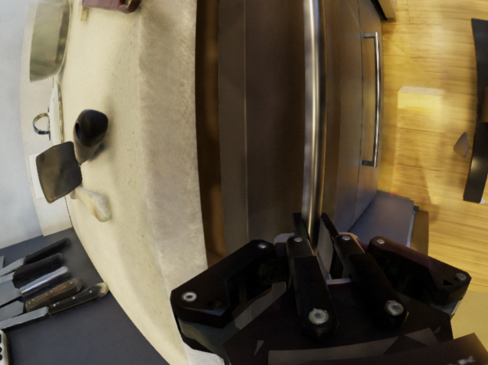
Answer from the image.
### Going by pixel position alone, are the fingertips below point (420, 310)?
No.

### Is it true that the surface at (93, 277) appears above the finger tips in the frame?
No.

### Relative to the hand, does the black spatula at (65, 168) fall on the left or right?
Left.

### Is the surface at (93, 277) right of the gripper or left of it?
Left.

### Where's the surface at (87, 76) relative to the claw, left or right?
Left.

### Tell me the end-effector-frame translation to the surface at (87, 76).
Left 20.3 cm / up 12.6 cm / forward 4.1 cm.

